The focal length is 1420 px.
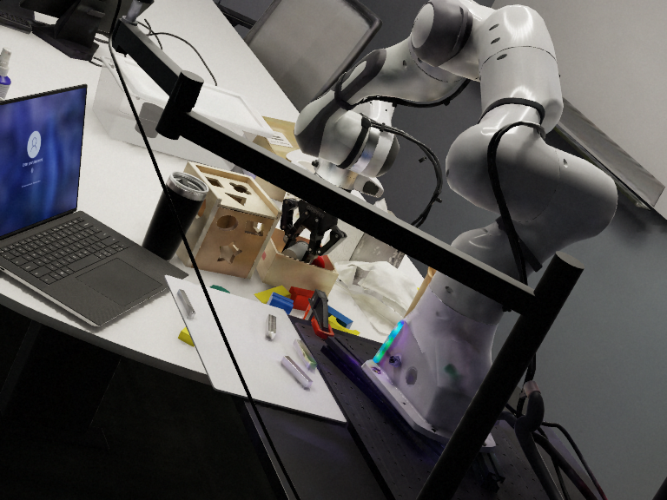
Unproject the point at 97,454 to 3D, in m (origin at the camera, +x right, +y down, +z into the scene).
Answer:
(-0.528, 0.458, 3.171)

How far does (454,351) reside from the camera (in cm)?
189.5

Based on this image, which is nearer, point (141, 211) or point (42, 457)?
point (141, 211)

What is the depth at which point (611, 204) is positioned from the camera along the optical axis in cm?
189.9

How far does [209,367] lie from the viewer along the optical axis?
5.938ft

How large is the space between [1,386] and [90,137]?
71.6 centimetres

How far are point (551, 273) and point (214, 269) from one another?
1180mm

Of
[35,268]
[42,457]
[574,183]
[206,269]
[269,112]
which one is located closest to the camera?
[574,183]

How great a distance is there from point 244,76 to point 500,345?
1192 mm

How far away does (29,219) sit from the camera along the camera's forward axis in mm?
2304

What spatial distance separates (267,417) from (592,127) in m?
2.605

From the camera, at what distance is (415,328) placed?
6.328 feet

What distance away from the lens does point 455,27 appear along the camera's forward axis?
6.728 feet

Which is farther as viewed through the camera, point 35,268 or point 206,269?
point 206,269

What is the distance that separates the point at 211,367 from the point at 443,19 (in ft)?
2.061

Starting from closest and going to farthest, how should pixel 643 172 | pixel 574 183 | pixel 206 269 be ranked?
pixel 574 183
pixel 206 269
pixel 643 172

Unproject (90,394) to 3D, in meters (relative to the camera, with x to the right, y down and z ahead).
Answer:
(-0.532, 0.317, 3.106)

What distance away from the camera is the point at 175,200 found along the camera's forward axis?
2.412 meters

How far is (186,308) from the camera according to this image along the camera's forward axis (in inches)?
75.82

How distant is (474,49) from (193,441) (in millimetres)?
1652

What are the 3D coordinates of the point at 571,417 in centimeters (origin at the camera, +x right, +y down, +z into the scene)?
(66.8, 47.3, 398.8)

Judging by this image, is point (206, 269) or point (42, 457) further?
point (42, 457)

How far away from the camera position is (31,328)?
3034 millimetres
